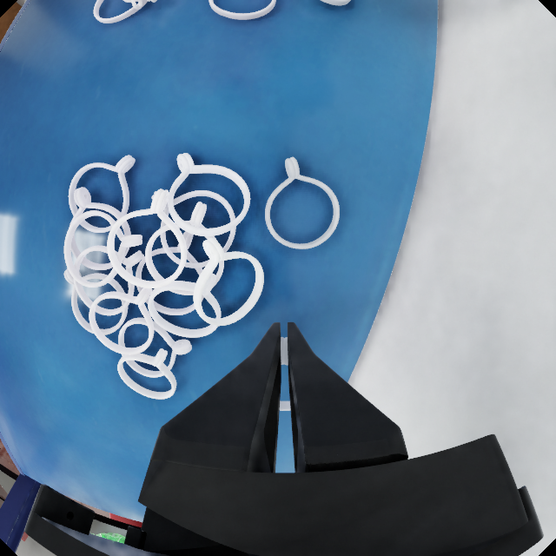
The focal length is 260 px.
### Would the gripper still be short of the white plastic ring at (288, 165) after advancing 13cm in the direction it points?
nope

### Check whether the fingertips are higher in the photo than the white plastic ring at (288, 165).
nope

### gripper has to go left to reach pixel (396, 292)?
nope

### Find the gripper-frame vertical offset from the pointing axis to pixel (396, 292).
1.5cm down

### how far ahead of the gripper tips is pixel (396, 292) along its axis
5.8cm

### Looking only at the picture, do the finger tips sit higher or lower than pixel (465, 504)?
higher

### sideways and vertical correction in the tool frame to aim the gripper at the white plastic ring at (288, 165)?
0.2cm to the right, then 6.6cm up

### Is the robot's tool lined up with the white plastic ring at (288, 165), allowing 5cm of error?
nope

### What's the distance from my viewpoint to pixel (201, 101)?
12.9cm

